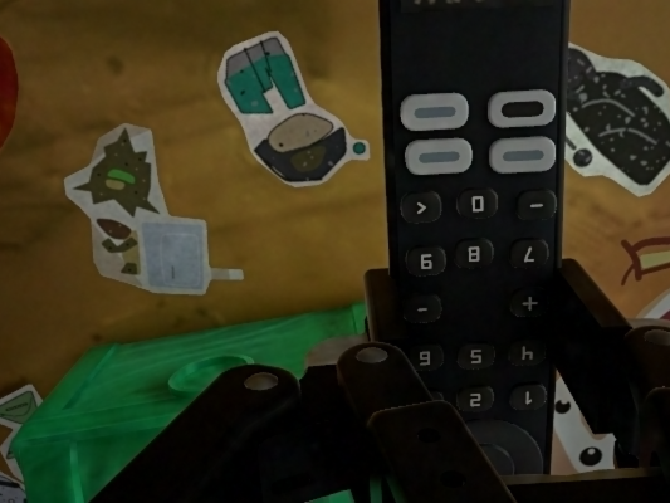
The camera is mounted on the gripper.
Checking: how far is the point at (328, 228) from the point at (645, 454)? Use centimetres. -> About 21.1 cm
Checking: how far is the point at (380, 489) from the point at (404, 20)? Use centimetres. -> About 8.5 cm
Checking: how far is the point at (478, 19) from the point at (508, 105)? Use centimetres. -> About 1.7 cm
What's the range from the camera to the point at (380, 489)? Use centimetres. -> About 9.9 cm
